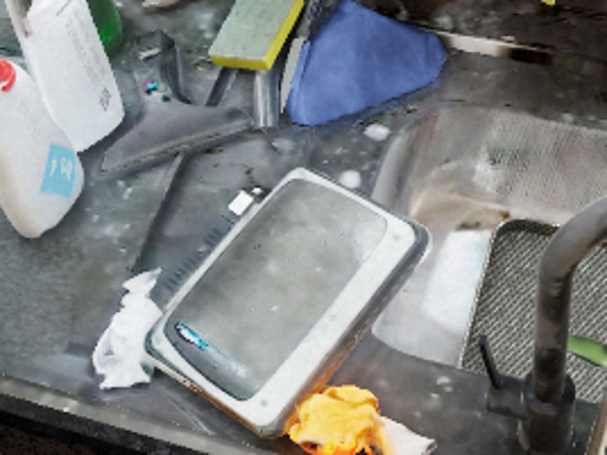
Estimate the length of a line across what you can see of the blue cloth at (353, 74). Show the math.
True size ≈ 12.6 cm
Edges: (298, 52), (404, 95)
Apparent size = √((404 - 298)² + (95 - 52)²) = 114 px
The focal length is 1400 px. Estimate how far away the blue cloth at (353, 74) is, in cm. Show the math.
Depth = focal length · true size / apparent size = 1400 · 12.6 / 114 = 154.7 cm
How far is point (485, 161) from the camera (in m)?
1.593
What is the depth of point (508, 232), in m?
1.619
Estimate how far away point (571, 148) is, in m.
1.522
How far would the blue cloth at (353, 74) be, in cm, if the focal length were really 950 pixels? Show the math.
Depth = focal length · true size / apparent size = 950 · 12.6 / 114 = 105.0 cm
